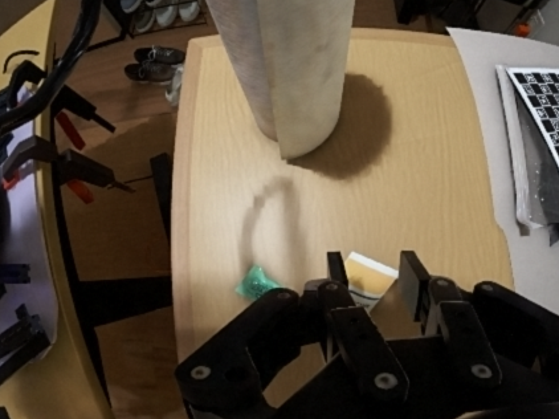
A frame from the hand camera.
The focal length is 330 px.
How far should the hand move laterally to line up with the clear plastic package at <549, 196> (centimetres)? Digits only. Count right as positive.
25.4
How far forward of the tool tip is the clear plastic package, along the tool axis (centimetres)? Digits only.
16.2
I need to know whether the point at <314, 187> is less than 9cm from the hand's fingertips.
No
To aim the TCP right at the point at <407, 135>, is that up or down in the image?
up
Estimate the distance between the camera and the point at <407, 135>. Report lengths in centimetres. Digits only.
36.4
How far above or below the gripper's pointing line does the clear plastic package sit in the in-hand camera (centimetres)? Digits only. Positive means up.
1.0
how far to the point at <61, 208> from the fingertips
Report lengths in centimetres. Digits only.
44.5
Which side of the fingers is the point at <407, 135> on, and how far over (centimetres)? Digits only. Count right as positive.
8.1
